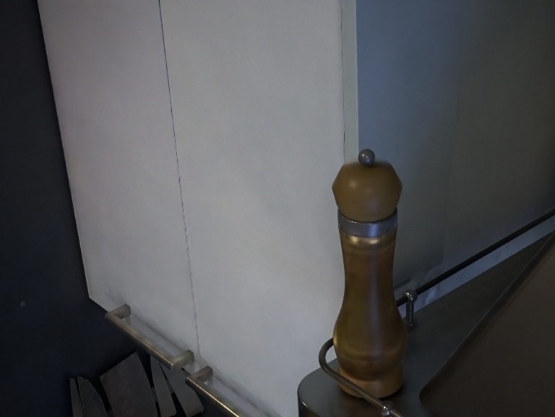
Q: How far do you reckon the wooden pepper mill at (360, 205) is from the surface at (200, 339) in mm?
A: 611 millimeters
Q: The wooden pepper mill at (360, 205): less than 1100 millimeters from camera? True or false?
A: True
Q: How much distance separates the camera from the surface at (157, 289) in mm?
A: 1438 millimeters
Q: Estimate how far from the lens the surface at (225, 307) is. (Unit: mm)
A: 1302 millimeters
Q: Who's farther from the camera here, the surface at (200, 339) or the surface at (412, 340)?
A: The surface at (200, 339)
